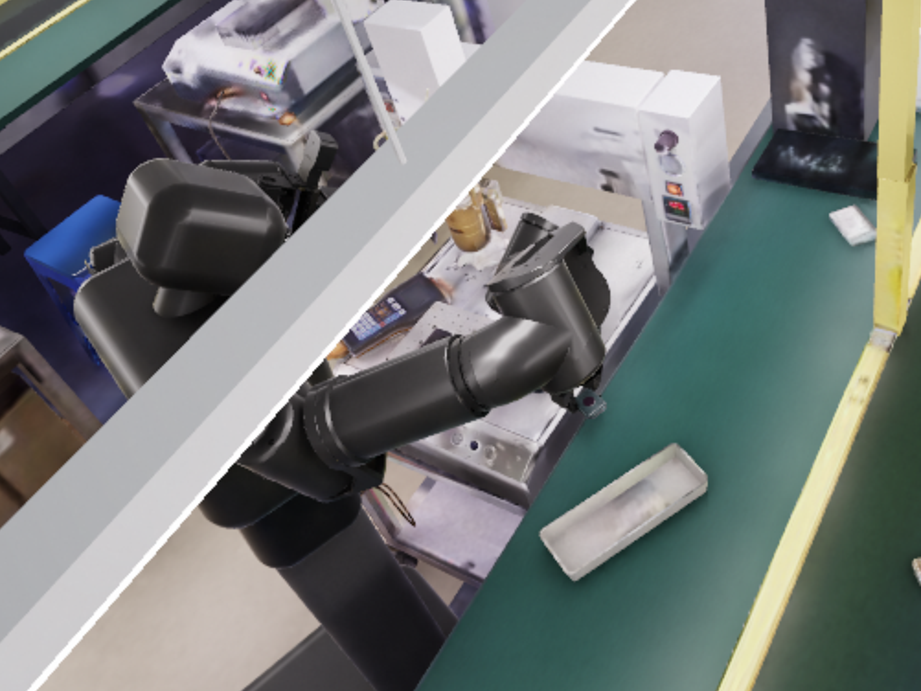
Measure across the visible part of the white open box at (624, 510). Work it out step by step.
Actual span ≈ 23.3 cm
Endpoints: (555, 557), (696, 463)
Span in the image = √((696 − 555)² + (557 − 463)²) = 169 px
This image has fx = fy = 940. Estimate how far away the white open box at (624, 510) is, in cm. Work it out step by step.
Depth = focal length × actual span / span in the image = 940 × 23.3 / 169 = 129.6 cm
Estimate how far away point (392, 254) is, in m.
0.636
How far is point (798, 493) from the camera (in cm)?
126.4
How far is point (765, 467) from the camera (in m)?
1.303
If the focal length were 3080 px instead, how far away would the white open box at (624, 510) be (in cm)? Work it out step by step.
Depth = focal length × actual span / span in the image = 3080 × 23.3 / 169 = 424.6 cm
